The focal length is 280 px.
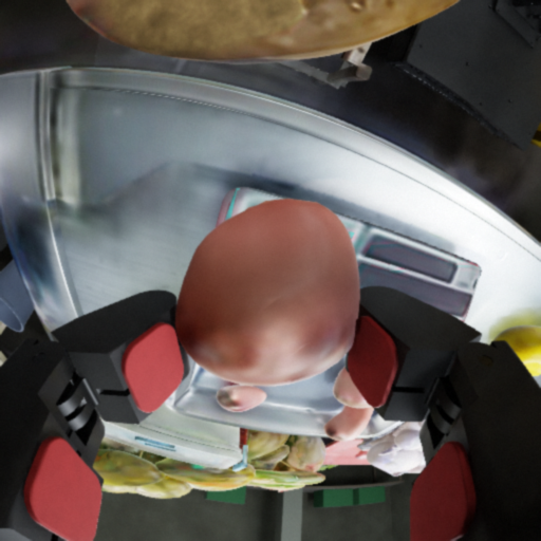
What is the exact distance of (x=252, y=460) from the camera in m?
0.720

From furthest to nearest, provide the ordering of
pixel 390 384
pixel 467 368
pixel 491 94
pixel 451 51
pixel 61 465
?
pixel 491 94
pixel 451 51
pixel 390 384
pixel 467 368
pixel 61 465

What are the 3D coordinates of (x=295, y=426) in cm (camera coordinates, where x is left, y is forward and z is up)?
(-4.0, 39.2, -24.8)

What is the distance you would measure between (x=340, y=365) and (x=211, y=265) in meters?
0.263

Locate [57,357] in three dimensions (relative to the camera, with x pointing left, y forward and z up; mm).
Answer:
(70, 69, -29)

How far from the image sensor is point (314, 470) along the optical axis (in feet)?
2.414

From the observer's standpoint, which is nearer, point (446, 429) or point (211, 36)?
point (446, 429)

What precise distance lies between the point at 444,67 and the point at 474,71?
0.103 m

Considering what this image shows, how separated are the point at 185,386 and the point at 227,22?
46.3 cm

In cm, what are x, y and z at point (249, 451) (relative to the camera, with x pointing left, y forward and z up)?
(6.2, 70.7, -54.4)

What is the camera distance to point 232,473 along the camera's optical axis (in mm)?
532

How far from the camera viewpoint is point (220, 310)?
9.5 cm

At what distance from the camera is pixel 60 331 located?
0.085 meters

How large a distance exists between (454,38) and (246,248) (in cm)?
81.9

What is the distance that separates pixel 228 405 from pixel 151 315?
0.297 m

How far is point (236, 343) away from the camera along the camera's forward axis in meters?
0.095

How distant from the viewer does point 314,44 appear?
237mm

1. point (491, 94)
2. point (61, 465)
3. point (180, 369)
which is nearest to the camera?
point (61, 465)

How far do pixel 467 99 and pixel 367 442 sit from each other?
1030 mm

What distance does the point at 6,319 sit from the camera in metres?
1.102

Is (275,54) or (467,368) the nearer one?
(467,368)

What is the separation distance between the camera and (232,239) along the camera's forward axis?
4.00 inches

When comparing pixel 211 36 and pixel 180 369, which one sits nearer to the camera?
pixel 180 369
